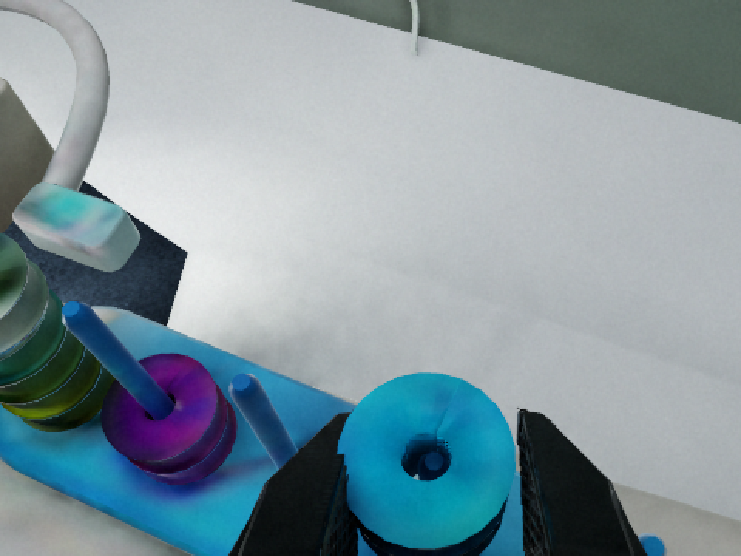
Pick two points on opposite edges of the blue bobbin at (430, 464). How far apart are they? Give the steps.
Physical span ≈ 1.9 cm
Edges: (344, 464), (515, 464)
Span in pixels = 515 - 344 = 171 px
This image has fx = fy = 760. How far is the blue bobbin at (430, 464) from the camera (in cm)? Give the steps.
Depth = focal length * physical span / span in pixels = 760 * 1.9 / 171 = 8.4 cm
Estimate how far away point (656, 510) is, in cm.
15.4
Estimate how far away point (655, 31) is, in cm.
54.4
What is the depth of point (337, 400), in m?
0.155
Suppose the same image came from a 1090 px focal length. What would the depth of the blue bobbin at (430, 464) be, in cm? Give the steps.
Depth = focal length * physical span / span in pixels = 1090 * 1.9 / 171 = 12.1 cm
